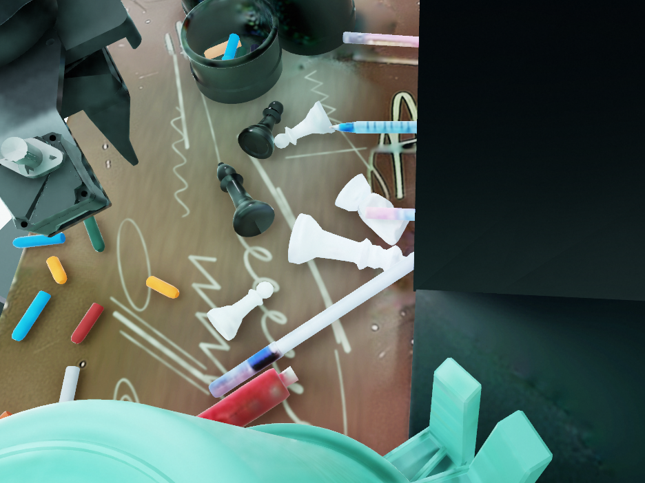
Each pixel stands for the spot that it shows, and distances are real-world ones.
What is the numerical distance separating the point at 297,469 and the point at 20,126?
0.160 metres

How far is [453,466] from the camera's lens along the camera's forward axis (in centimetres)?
23.8

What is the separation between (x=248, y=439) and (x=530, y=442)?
67 mm

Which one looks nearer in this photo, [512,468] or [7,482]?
[7,482]

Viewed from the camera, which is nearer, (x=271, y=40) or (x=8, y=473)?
(x=8, y=473)

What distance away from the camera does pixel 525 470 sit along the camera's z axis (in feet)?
0.436

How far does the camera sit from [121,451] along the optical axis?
0.112 m

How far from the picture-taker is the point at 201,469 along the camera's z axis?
10.8cm

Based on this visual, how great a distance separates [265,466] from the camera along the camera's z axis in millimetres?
121

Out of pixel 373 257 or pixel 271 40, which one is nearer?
pixel 373 257

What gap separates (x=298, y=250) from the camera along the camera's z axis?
0.318m

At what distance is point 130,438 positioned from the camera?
0.113m

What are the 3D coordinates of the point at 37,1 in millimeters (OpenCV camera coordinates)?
(-108, -92, 234)

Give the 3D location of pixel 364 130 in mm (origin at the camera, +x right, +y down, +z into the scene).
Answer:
(26, -67, 354)

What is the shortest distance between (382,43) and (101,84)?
19.7 centimetres

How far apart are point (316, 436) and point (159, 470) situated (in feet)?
0.439

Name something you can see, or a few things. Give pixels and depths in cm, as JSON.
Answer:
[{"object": "white pen", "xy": [325, 320], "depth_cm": 30.5}, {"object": "blue crayon", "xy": [33, 314], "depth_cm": 34.2}]

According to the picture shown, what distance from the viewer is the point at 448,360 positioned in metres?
0.173
